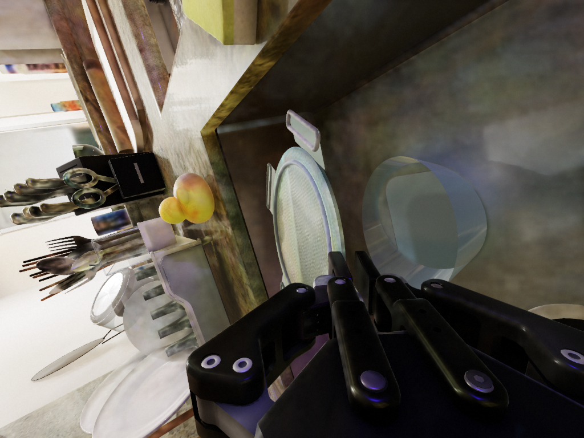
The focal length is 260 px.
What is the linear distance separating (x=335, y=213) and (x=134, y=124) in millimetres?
628

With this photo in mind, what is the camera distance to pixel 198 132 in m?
0.313

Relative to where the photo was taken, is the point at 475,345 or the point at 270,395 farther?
the point at 270,395

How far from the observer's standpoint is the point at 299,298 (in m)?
0.108

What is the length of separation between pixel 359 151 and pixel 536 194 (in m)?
0.175

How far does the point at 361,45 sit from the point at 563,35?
12.1 cm

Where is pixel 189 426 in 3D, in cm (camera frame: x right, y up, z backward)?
(-21.3, -43.2, -55.0)

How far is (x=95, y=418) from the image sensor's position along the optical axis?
47.0 centimetres

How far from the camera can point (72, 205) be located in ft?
1.931

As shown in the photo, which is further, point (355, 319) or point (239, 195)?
point (239, 195)

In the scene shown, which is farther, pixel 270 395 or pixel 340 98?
pixel 270 395

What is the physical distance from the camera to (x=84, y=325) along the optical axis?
4.439ft

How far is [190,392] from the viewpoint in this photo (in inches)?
3.16

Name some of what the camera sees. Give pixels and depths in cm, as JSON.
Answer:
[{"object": "dish rack", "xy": [188, 255], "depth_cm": 40.0}, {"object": "spoon", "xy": [55, 268], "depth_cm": 44.9}, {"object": "translucent bowl", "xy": [436, 221], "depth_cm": 27.2}, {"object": "long brown cylinder", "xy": [112, 120], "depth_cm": 76.7}]

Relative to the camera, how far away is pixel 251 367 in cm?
7.5

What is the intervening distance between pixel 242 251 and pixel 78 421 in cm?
73.5

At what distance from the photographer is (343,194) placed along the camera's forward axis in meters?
0.374

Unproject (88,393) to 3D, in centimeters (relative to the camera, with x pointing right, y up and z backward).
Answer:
(-58.5, -50.0, -75.8)
